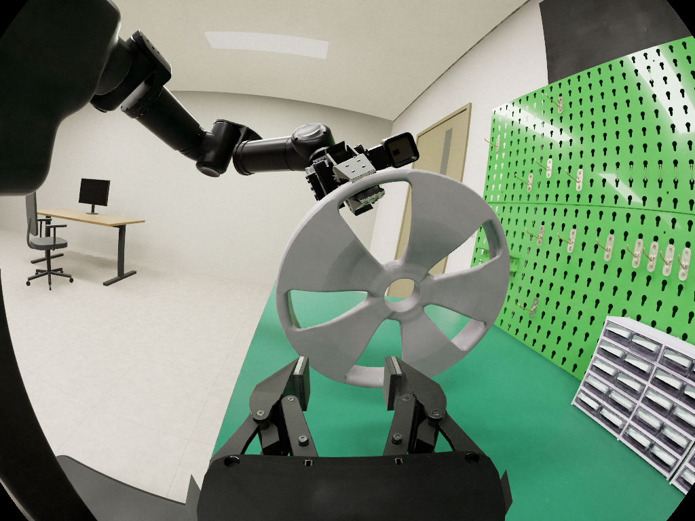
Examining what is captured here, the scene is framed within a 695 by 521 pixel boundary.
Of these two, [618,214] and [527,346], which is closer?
[618,214]

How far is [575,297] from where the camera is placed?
66.0 centimetres

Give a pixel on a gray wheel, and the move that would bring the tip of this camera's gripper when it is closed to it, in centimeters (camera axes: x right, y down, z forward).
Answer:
(440, 226), offset (9.8, -10.4, 12.8)

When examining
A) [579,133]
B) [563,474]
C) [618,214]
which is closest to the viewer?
[563,474]

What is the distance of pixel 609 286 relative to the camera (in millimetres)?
540

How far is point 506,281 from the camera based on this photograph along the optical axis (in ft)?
1.073

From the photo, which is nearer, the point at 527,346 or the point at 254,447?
the point at 254,447

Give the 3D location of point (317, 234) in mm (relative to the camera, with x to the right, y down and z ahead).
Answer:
(-30, -26, 276)

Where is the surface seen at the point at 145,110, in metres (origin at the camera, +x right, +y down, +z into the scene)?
(-0.362, -0.268, 0.369)

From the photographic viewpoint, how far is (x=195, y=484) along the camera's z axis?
6.2 cm

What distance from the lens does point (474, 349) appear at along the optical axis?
30.00 inches

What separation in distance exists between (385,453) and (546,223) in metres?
1.027

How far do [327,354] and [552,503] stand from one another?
39.3 centimetres

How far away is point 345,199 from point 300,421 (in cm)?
21.3

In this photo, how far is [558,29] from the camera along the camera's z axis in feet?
2.334

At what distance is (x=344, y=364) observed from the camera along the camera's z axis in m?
0.344

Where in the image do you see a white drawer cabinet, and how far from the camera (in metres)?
(620,377), 0.353 metres

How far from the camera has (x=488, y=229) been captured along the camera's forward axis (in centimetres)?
31.8

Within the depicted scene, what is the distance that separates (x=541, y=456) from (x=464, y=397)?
20.9cm
